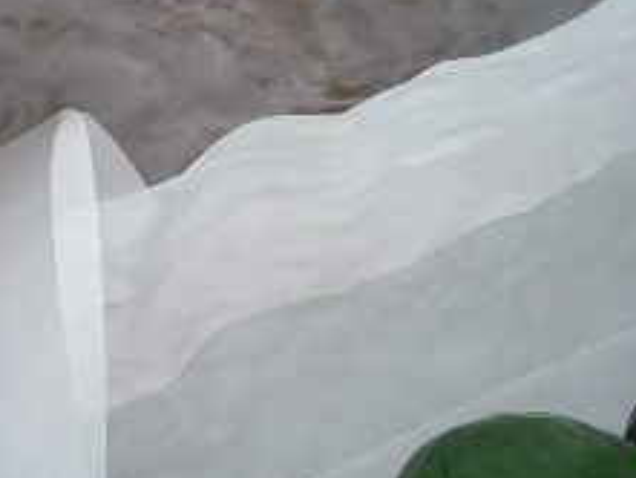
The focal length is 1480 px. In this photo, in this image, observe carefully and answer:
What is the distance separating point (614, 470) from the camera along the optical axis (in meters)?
0.43

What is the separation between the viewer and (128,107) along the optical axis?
531mm

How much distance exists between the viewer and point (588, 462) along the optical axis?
16.79 inches

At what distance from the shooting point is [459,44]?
1.811 feet

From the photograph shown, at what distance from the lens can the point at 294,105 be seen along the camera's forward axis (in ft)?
1.76

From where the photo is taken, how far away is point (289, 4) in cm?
55.4
